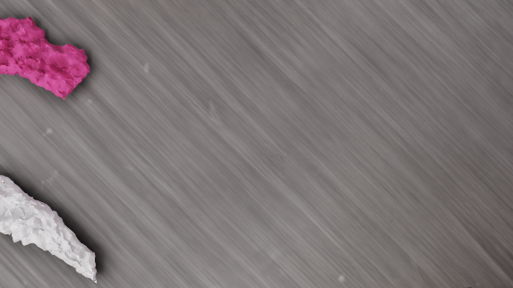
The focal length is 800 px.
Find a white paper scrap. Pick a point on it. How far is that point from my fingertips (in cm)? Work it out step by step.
Where the fingertips would meet: at (206, 276), depth ≈ 14.1 cm
White paper scrap: at (21, 213), depth ≈ 42.1 cm
Forward = object depth − fingertip depth = 42.1 − 14.1 = 28.0 cm
Right of the fingertips ≈ -9.1 cm
Down from the fingertips ≈ 0.7 cm
Straight-line distance = √(forward² + right² + down²) = √(28.0² + (-9.1)² + 0.7²) = 29.4 cm
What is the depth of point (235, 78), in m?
0.437
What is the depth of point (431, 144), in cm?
43.3
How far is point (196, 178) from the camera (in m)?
0.434
